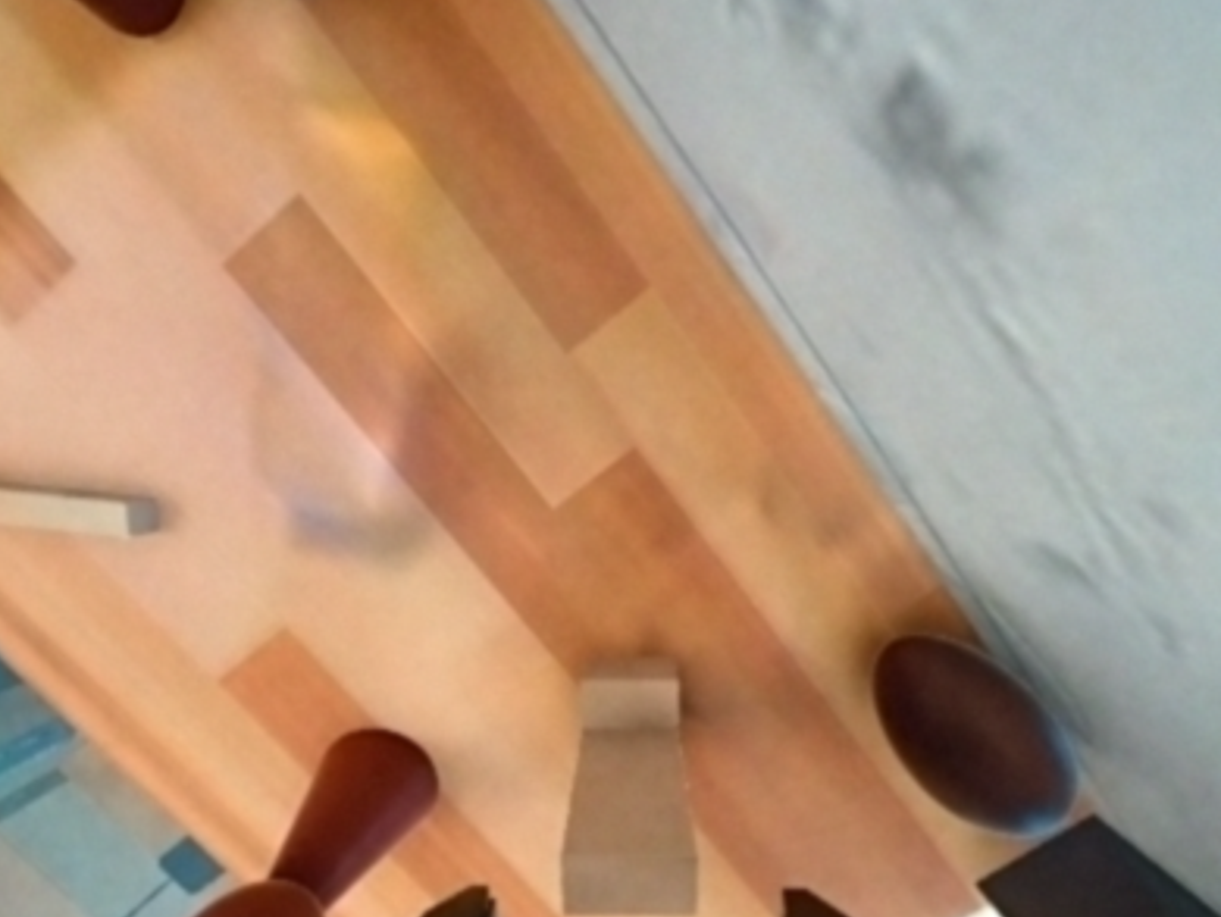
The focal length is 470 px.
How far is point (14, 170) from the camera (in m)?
0.124
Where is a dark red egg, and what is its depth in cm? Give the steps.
Pixel: (934, 733)
Edge pixels: (920, 786), (1023, 683)
Size in pixels = √((1023 − 920)² + (786 − 683)²) = 146 px
Actual size ≈ 3.7 cm
Depth = focal length × actual size / size in pixels = 470 × 3.7 / 146 = 11.9 cm
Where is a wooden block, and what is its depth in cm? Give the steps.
Pixel: (637, 780)
Edge pixels: (572, 787), (687, 787)
Size in pixels = 687 − 572 = 115 px
Actual size ≈ 2.7 cm
Depth = focal length × actual size / size in pixels = 470 × 2.7 / 115 = 11.0 cm
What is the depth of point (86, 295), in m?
0.130
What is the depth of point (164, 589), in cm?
14.5
